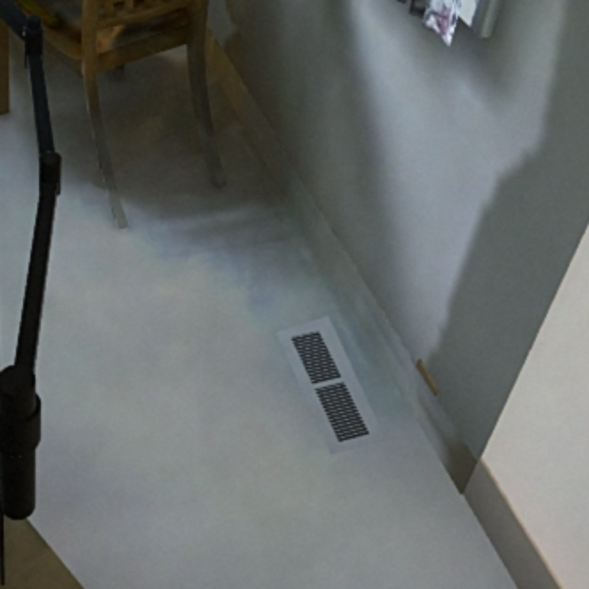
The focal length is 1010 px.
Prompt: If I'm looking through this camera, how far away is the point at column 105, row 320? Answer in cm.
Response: Approx. 234 cm.

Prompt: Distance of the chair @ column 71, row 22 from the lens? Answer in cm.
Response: Approx. 238 cm.

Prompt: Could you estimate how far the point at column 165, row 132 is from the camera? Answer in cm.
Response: Approx. 286 cm.

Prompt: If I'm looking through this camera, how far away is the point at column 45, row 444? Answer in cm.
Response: Approx. 209 cm.

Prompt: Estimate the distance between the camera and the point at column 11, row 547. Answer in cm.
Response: Approx. 103 cm.

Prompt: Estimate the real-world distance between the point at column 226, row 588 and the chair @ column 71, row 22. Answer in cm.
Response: Approx. 134 cm.

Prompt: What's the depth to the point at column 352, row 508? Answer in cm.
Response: Approx. 212 cm.

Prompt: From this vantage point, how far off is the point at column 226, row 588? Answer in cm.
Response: Approx. 196 cm.

